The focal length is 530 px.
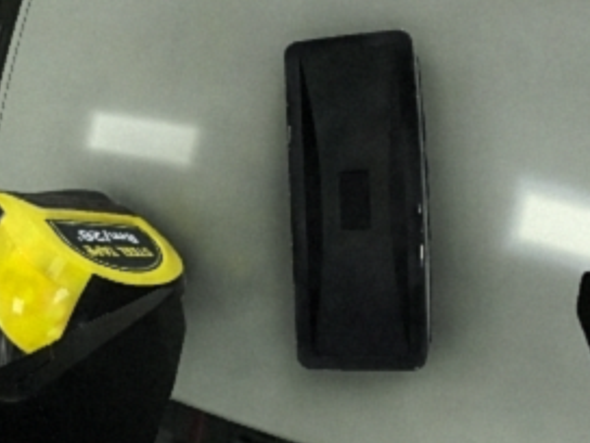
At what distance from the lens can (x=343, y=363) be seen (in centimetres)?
18.6

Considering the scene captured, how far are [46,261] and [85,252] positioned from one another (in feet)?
0.053

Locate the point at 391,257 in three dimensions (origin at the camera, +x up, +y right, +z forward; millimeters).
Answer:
(-12, 34, 182)

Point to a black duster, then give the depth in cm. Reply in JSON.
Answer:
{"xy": [363, 200], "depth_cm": 18.5}

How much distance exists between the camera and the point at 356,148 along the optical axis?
0.186 m

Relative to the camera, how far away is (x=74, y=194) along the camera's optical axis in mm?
219

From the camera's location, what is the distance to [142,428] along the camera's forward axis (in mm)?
87

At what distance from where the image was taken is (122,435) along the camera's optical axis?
0.080 meters

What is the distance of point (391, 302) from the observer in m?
0.182

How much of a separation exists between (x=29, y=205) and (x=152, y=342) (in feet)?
0.388

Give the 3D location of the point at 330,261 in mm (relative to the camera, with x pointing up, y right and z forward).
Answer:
(-14, 13, 189)

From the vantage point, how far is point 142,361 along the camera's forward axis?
89 millimetres

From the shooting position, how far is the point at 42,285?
163 mm

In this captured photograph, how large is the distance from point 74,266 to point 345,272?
94mm
